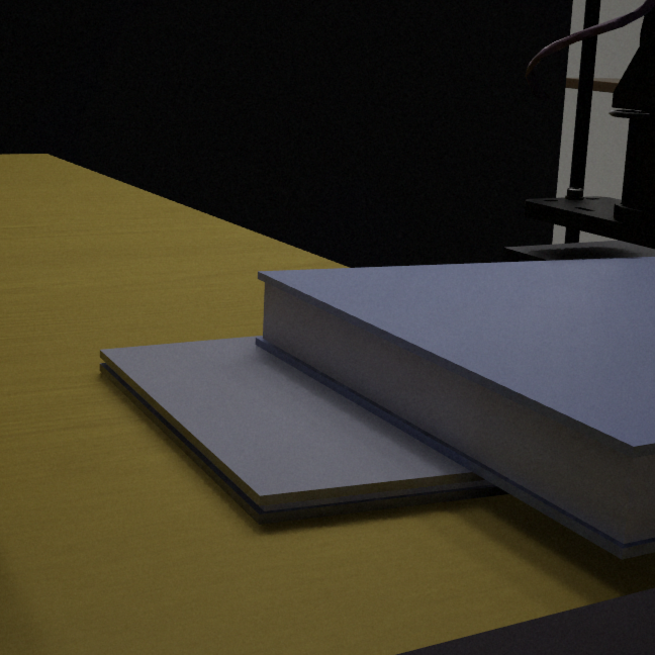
Q1. farther from camera: the point at (588,480) or the point at (569,213)?
[A] the point at (588,480)
[B] the point at (569,213)
A1. B

Q2. farther from camera: the point at (487,410) or the point at (504,629)?
[A] the point at (504,629)
[B] the point at (487,410)
A2. B

Q3. Depth reading at the point at (419,358)?
[A] 40.4 centimetres
[B] 68.2 centimetres
[C] 14.2 centimetres
[D] 24.0 centimetres
A3. A

Q4. Are the camera and the point at (388,303) separated by more than 20 centimetres?
[A] No
[B] Yes
A4. B

Q5. Estimate the true distance between the point at (569,213) and the point at (504,629).
[A] 13.8 centimetres
[B] 57.7 centimetres
[C] 28.2 centimetres
A5. B

